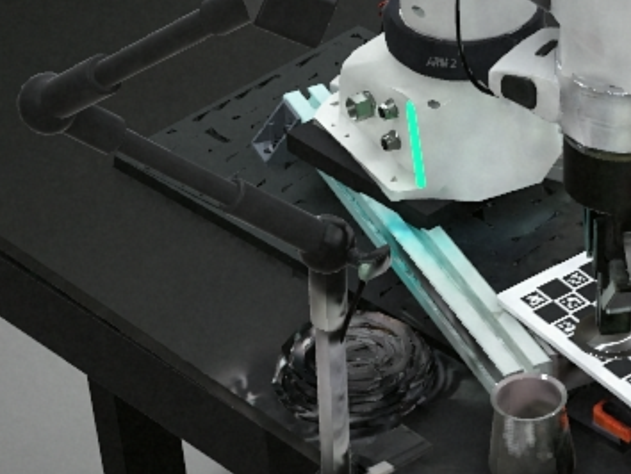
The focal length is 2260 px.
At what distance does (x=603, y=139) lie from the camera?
1.444 meters

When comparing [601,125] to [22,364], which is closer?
[601,125]

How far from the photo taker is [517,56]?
1496mm

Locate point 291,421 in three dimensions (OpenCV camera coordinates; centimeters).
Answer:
(-1.8, 14.0, 171.6)

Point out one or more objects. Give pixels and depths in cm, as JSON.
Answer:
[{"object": "metal container", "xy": [544, 455], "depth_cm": 160.2}]

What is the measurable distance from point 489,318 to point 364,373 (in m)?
0.106

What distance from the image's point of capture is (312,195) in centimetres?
194.9

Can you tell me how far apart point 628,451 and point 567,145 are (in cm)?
28.3

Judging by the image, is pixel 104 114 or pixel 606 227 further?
pixel 606 227

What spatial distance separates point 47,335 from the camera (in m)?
2.064

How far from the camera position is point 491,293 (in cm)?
173.8

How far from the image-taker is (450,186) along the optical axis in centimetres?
181.8

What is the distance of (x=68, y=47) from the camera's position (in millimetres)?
2235

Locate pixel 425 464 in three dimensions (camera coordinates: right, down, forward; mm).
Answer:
(81, 167, 1660)

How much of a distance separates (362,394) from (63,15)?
2.473 ft

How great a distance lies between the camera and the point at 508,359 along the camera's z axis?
5.471ft

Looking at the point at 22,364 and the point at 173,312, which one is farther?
the point at 22,364

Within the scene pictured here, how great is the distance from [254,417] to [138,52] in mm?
544
